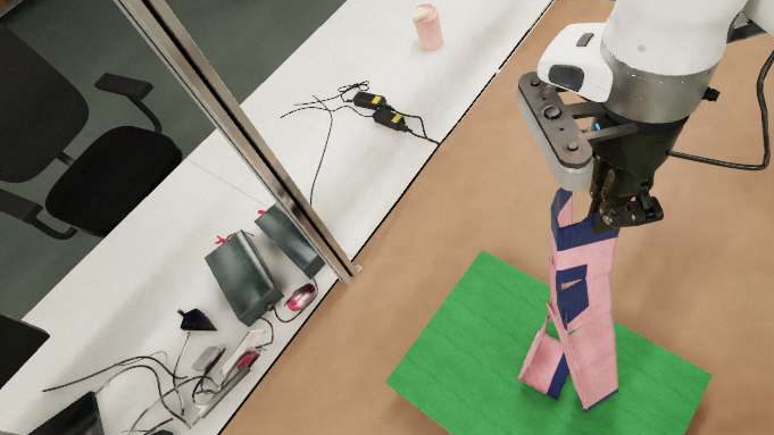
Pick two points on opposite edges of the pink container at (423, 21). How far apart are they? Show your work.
Actual size ≈ 14.9 cm
Edges: (421, 4), (436, 50)
Size in pixels = √((436 − 421)² + (50 − 4)²) = 48 px
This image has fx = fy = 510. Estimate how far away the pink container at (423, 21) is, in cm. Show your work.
Depth = focal length × actual size ÷ size in pixels = 510 × 14.9 ÷ 48 = 158.3 cm
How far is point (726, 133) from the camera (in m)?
1.315
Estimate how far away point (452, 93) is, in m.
1.587
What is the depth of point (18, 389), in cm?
131.6
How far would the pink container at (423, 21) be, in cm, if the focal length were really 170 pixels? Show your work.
Depth = focal length × actual size ÷ size in pixels = 170 × 14.9 ÷ 48 = 52.8 cm
